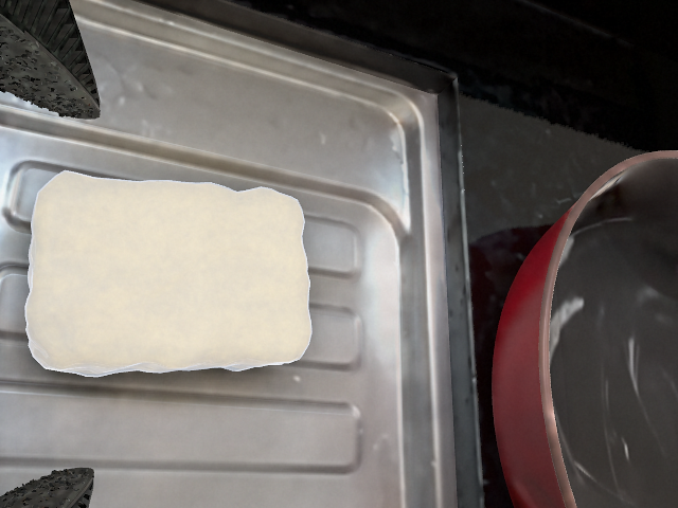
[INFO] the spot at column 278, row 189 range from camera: 0.307 metres
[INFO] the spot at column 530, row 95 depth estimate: 0.367 metres
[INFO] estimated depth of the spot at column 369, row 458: 0.284 metres
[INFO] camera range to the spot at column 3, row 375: 0.232 metres
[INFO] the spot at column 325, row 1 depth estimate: 0.320 metres
